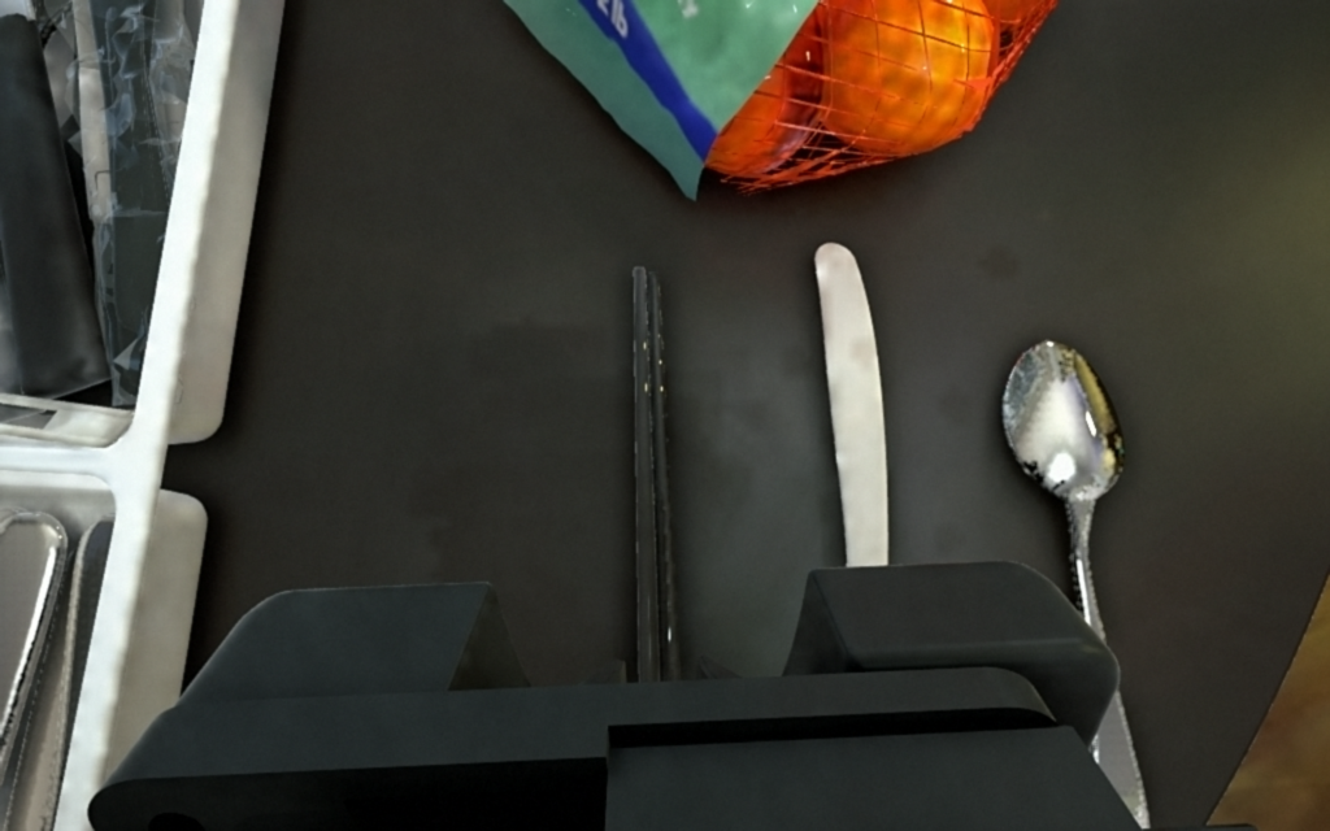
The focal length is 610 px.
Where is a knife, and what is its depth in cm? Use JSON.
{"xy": [865, 531], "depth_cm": 18.7}
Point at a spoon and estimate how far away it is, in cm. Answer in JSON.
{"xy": [1082, 436], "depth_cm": 18.3}
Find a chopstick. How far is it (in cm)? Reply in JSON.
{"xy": [666, 658], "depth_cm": 18.0}
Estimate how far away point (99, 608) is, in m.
0.15
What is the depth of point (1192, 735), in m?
0.18
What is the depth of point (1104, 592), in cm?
18.8
